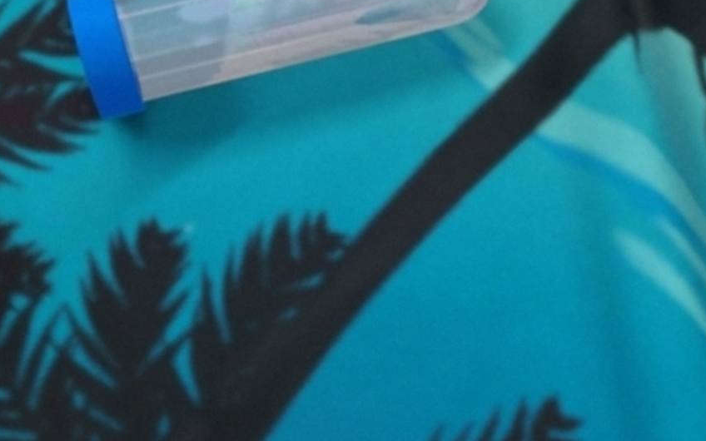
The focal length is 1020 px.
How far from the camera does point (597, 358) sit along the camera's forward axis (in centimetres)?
26.1

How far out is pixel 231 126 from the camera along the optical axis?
0.284m

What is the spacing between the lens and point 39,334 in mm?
265

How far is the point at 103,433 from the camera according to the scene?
0.257m

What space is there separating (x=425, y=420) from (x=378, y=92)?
92 millimetres

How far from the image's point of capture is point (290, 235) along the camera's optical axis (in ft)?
0.897

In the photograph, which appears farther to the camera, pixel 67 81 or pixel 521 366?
pixel 67 81

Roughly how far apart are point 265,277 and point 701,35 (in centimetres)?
14.3

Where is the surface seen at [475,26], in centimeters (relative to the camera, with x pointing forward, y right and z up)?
(29.5, 3.5, 5.6)

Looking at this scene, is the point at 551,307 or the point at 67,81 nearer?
the point at 551,307

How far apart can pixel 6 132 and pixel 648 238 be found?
174mm

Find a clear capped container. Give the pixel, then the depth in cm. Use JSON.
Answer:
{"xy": [208, 12], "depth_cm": 26.3}

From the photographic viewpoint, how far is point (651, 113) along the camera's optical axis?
0.874 feet

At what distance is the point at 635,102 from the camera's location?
26.7cm

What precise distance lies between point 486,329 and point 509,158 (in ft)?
0.160

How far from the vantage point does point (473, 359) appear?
262mm

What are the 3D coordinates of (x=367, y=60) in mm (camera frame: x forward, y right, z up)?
(291, 4, 46)

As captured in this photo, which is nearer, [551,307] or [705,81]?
[551,307]
